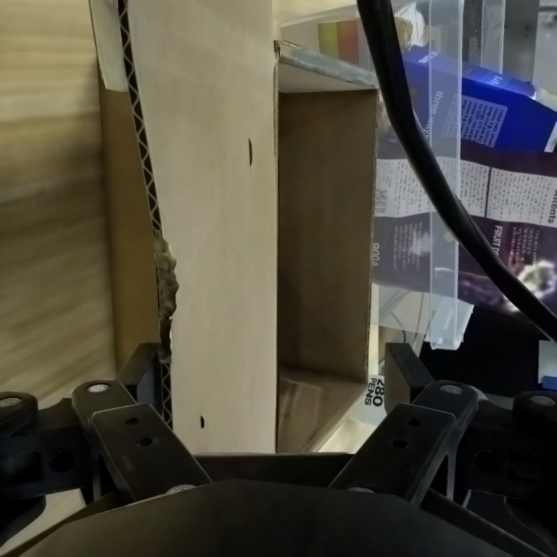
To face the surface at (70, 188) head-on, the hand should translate 10.7 cm left and 4.9 cm up.
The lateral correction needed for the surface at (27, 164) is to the left.
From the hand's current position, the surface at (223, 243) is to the left.
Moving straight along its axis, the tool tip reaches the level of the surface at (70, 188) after 13.0 cm.
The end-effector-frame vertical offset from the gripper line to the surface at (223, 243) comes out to 3.6 cm up.
